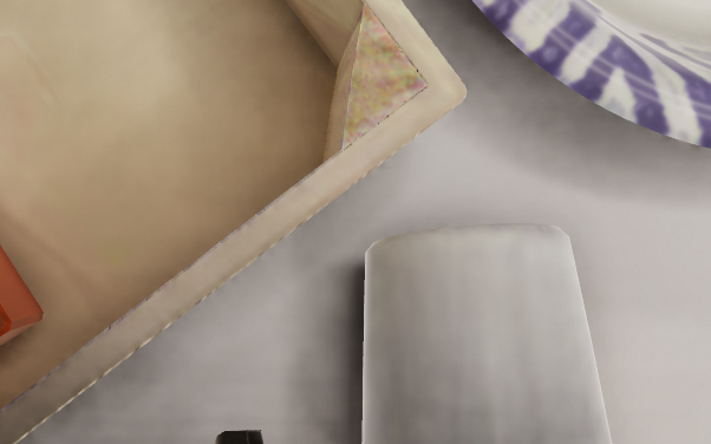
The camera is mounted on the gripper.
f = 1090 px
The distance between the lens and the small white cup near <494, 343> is 17.8 cm.
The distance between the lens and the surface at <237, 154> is 21.2 cm.
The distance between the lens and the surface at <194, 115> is 21.2 cm.
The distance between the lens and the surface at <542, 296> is 18.2 cm.
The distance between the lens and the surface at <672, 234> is 22.4 cm.
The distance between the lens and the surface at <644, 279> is 22.3 cm.
